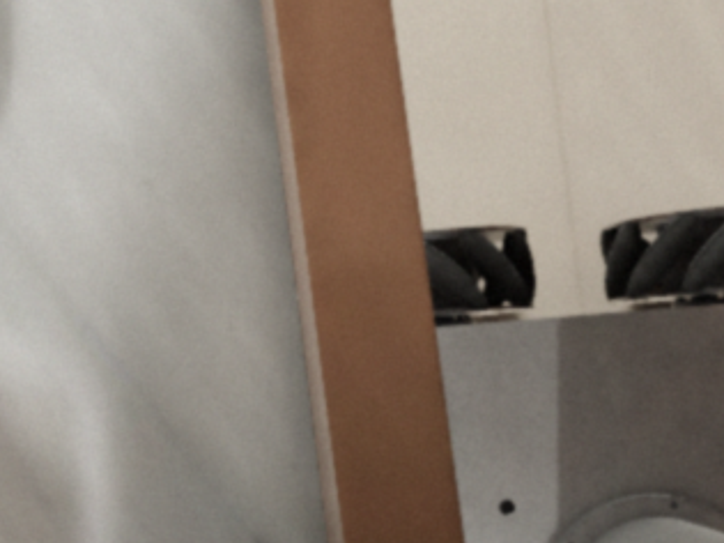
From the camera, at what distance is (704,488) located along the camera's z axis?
3.046 feet

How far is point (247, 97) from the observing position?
19.3 centimetres

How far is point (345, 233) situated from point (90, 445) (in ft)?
0.189

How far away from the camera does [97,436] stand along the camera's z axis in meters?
0.184

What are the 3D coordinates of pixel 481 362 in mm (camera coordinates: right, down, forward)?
(91, 75, 912)

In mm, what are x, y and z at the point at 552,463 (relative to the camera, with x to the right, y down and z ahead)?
(148, 156, 913)

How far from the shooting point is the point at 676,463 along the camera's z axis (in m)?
0.927

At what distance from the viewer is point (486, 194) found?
1.232 metres

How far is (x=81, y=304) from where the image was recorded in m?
0.185

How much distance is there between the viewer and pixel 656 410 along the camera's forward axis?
92.9cm

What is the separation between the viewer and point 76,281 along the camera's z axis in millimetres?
185

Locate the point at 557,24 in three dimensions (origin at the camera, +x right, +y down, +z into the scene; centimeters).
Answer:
(20.6, -27.1, 126.0)

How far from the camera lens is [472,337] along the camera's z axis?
913mm
